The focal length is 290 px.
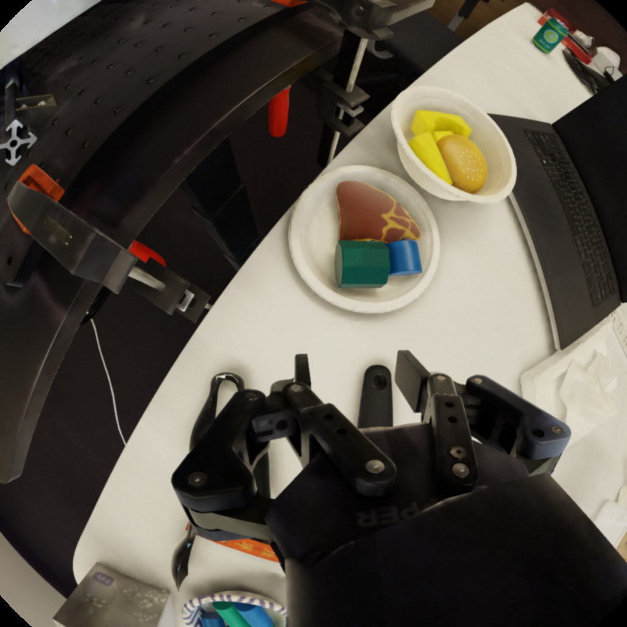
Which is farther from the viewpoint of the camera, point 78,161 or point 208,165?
point 208,165

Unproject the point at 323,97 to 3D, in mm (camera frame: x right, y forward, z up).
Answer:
(8, 191, 176)

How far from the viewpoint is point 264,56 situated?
0.126 metres

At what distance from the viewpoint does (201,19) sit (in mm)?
114

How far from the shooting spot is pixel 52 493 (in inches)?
32.71

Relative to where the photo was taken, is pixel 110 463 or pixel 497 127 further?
pixel 110 463

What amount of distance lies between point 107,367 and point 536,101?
1.519 metres

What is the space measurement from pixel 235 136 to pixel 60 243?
1252mm

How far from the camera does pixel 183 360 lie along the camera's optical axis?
25.2 cm

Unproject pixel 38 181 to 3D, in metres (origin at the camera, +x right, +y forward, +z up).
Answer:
(-0.139, 0.089, 0.067)

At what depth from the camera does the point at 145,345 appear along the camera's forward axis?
0.955 m

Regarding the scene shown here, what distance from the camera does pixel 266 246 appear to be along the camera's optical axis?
0.268 metres

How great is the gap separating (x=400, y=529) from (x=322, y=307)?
23.6 centimetres

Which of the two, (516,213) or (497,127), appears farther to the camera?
(516,213)

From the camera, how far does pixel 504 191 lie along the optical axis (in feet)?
0.769

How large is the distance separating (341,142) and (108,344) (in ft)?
4.139

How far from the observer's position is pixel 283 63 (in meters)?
0.127

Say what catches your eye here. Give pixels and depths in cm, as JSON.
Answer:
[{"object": "paper napkin", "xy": [585, 394], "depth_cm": 26.1}, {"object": "green eight-sided block", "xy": [363, 268], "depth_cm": 23.2}]
